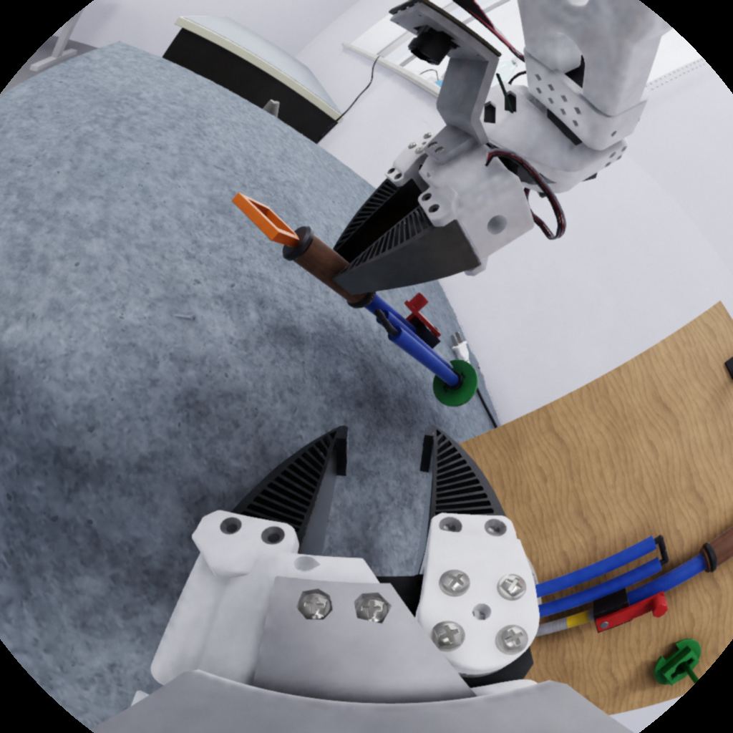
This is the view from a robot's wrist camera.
Q1. Between pixel (368, 142) and the green disc at (472, 381), what's the distance in cm? A rough figure will do. Tell me briefly.
A1. approx 83 centimetres

Q2. Give the depth of pixel (404, 252) relative to the camera. I need it in cm. A rough figure will do. Answer in a sentence.
A2. The camera is 13 centimetres from pixel (404, 252).

Q3. The green disc at (472, 381): less than 9 centimetres from camera?
A3. no

